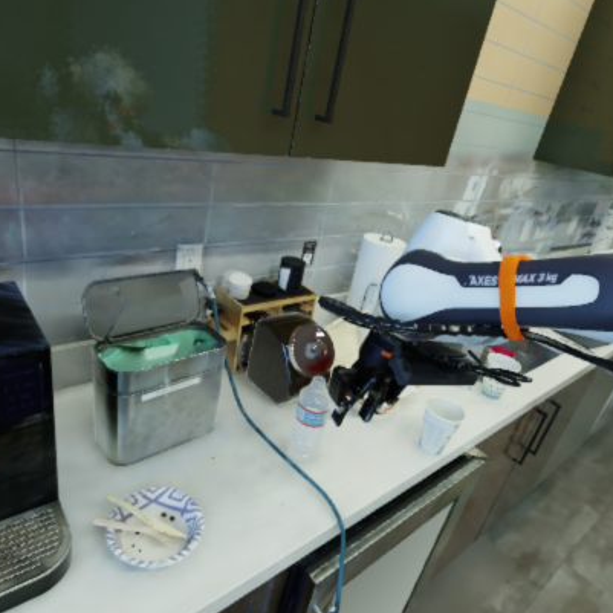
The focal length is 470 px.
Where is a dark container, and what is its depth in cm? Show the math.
Location: (272, 344)
Edges: (278, 404), (283, 313)
Size in the image = sqrt((283 - 278)**2 + (404 - 313)**2) = 91 px
Actual size ~ 21.9 cm
Depth = focal length * actual size / size in the image = 470 * 21.9 / 91 = 113.1 cm
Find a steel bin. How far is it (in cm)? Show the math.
Location: (139, 332)
Edges: (149, 273), (166, 450)
Size in the image = sqrt((166 - 149)**2 + (450 - 273)**2) = 178 px
Actual size ~ 35.4 cm
Depth = focal length * actual size / size in the image = 470 * 35.4 / 178 = 93.5 cm
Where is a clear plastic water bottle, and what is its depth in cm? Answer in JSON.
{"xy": [308, 415], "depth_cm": 91.6}
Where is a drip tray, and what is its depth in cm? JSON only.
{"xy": [3, 581], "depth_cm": 62.3}
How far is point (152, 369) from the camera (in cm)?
82.1
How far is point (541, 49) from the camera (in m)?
1.70
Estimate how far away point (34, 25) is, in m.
0.48
